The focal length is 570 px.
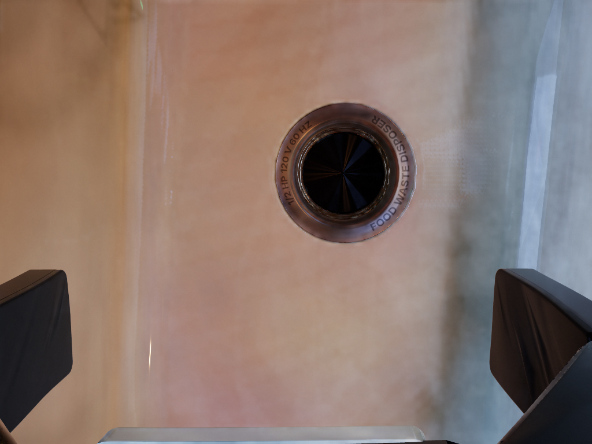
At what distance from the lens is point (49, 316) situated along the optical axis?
0.105m

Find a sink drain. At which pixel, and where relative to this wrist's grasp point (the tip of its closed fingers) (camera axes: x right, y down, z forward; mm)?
[370, 173], offset (70, -62, 391)

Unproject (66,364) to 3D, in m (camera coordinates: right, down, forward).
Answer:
(-0.046, 0.028, 0.114)

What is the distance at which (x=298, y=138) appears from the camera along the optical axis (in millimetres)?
473

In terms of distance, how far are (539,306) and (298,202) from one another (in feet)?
1.274

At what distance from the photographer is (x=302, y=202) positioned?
48.9 centimetres

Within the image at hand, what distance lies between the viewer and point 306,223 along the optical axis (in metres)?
0.479

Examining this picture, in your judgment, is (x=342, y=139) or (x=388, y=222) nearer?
(x=388, y=222)

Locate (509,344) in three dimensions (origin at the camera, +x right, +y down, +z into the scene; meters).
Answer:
(0.040, 0.023, 0.107)

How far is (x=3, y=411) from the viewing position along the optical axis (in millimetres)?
90

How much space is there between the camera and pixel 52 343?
0.350ft

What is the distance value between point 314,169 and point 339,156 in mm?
25

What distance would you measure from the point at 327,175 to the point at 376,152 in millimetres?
49

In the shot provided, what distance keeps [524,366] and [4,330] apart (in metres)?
0.086

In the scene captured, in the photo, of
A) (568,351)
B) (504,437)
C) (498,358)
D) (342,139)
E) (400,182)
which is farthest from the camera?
(342,139)

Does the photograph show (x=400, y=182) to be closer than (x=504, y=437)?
No

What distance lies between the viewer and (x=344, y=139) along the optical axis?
0.516 metres

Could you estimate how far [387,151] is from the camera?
1.654ft
